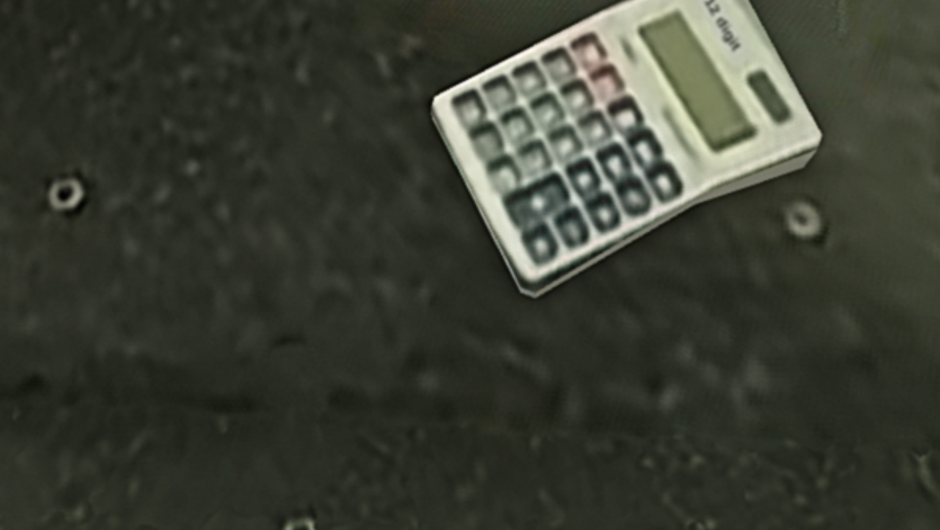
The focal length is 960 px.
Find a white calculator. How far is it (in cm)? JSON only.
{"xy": [533, 143], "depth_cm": 38.5}
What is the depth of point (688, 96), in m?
0.386
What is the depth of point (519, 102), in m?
0.391
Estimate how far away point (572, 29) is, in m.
0.400
